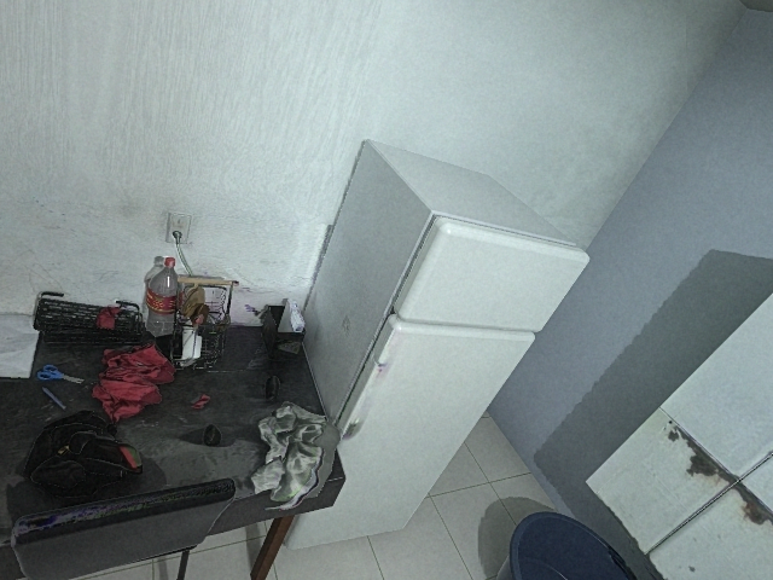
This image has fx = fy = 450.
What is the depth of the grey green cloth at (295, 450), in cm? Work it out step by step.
Physical size ≈ 32.5 cm
Edge pixels: (289, 508), (301, 408)
Apparent size = √((301 - 289)² + (508 - 408)²) = 101 px
Depth = focal length × physical size / apparent size = 450 × 32.5 / 101 = 144.8 cm
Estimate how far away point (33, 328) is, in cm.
152.9
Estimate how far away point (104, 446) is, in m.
1.24
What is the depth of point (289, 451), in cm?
145.5
